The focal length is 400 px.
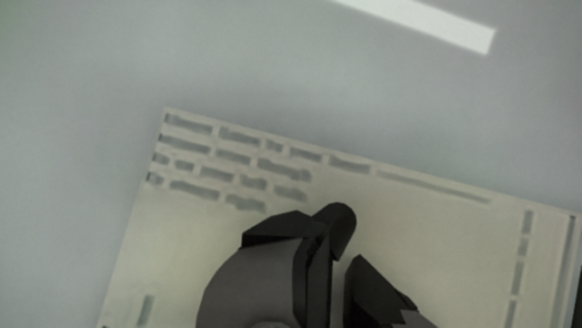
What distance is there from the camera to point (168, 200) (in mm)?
132

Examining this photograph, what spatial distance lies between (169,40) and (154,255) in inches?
2.89

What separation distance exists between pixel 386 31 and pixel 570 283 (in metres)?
0.102

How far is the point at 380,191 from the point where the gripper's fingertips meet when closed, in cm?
3.2

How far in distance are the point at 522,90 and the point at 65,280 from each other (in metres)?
0.165

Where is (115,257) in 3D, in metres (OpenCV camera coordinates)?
(-0.058, 0.031, 0.131)

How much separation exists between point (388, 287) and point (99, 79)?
11.5 centimetres

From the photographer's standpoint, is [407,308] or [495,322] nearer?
[407,308]

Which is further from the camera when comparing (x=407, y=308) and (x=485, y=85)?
(x=485, y=85)

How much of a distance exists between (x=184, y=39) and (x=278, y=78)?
3.6 centimetres

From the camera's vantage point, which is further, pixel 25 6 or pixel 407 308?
pixel 25 6

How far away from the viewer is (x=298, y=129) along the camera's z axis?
0.136 metres

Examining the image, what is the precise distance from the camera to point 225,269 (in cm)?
7.6

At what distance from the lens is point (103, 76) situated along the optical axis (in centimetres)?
13.9

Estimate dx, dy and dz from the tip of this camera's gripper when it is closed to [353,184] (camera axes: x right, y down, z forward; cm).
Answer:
(0.6, -2.9, 1.0)

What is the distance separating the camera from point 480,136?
0.445 ft

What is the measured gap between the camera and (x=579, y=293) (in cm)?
12.8

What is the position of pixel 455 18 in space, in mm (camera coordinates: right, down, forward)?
(57, -51, 141)

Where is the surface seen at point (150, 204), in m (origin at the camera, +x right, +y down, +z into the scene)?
(-0.046, 0.013, 0.132)

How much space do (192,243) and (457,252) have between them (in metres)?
0.086

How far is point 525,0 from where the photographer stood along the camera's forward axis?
0.141 m

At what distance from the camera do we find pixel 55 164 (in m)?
0.135

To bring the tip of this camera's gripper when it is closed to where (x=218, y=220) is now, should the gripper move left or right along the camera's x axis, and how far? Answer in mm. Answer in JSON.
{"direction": "left", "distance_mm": 38}

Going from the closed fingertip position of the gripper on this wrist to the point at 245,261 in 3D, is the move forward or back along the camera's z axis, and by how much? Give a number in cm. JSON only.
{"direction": "back", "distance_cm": 4.5}

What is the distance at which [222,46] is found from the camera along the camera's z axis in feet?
0.459
